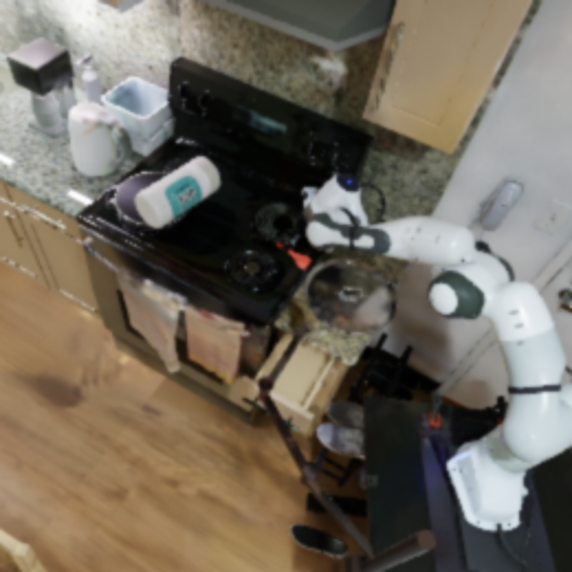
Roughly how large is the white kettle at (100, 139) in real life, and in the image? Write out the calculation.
Actual span: about 24.3 cm
Edges: (100, 105), (100, 175)
Apparent span = 175 - 105 = 70 px
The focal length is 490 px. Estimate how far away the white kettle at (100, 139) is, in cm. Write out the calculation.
Depth = focal length * actual span / apparent span = 490 * 24.3 / 70 = 170.1 cm
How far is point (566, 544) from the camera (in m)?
1.255
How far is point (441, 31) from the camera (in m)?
1.030
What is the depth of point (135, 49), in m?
1.845
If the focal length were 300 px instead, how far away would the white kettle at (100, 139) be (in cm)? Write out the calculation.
Depth = focal length * actual span / apparent span = 300 * 24.3 / 70 = 104.1 cm
